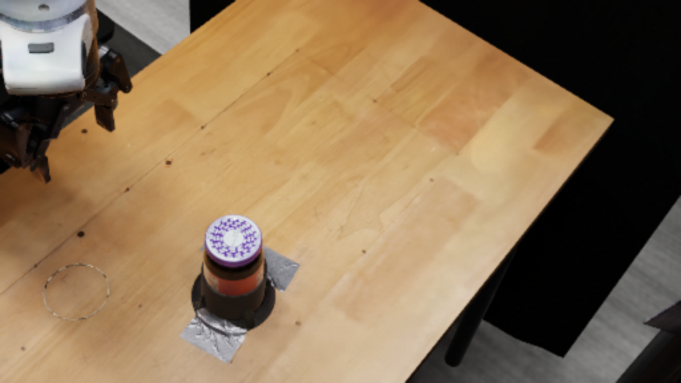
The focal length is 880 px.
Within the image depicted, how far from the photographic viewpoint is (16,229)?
114.0cm

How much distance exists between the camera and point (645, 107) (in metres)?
1.410

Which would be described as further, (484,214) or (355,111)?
(355,111)

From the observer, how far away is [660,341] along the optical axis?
157.3 cm

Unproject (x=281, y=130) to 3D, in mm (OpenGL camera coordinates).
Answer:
(-86, 88, -1278)

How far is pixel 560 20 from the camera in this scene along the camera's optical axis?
1.378 meters

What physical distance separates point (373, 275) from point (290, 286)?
11.0 cm

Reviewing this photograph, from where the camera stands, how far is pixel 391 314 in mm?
1122

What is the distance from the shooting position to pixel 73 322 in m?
1.073

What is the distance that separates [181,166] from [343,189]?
0.748ft

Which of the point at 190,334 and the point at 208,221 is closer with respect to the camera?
the point at 190,334

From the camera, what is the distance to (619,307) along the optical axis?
2.165 meters

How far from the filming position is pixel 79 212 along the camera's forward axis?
3.821 ft

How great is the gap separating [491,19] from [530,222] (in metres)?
0.410

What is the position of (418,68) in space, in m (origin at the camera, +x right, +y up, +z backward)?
(0.122, 0.193, -1.377)

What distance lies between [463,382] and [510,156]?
2.849ft

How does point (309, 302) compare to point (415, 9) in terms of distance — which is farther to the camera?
point (415, 9)
